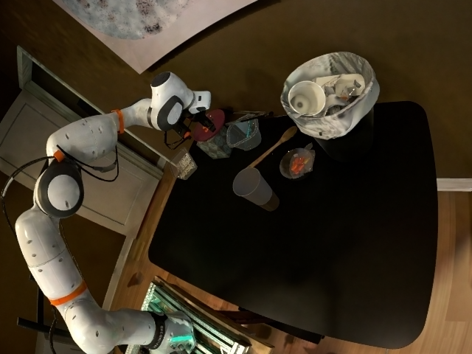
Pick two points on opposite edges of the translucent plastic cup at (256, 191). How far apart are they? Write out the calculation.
True span: about 8.4 cm
Opposite edges: (251, 202), (263, 178)
Span in the image = sqrt((263 - 251)^2 + (202 - 178)^2) = 27 px
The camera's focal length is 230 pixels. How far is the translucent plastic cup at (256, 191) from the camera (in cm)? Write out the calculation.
Distance from the camera = focal length * true span / span in the image = 230 * 8.4 / 27 = 71.6 cm
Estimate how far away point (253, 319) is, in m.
0.881
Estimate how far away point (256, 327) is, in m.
1.229
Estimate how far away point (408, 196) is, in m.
0.516
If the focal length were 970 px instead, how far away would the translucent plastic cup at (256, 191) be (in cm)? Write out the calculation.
Distance from the camera = focal length * true span / span in the image = 970 * 8.4 / 27 = 301.8 cm
